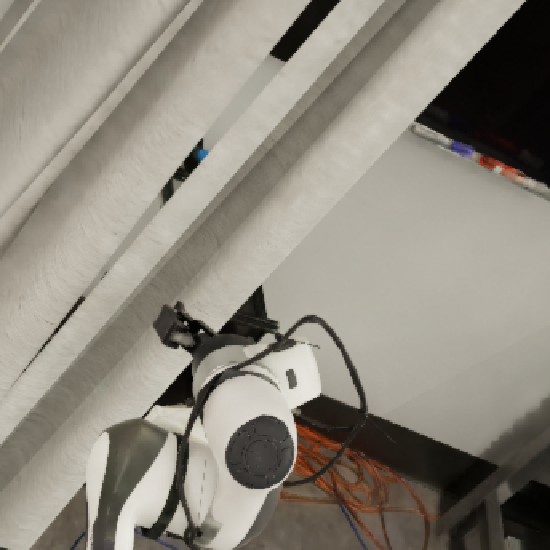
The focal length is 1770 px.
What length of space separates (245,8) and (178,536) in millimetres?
530

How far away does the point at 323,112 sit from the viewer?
195.5 centimetres

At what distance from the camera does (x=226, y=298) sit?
2023mm

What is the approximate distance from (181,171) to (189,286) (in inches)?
56.99

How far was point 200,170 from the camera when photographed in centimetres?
187.5

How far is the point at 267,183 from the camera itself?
6.619ft

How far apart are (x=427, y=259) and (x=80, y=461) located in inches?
66.14

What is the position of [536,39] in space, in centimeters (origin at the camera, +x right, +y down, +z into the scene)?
(49.0, -44.2, 329.5)

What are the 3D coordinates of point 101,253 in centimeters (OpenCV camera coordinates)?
(-19.0, -2.4, 194.6)

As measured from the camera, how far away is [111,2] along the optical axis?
1.883 metres

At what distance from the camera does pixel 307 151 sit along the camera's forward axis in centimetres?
196.2

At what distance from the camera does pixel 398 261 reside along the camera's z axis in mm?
3789

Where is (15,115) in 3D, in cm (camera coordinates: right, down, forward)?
(-29.4, -18.0, 200.9)

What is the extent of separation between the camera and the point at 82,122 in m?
1.910

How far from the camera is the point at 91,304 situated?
199.6 centimetres

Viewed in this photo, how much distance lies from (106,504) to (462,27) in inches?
22.95
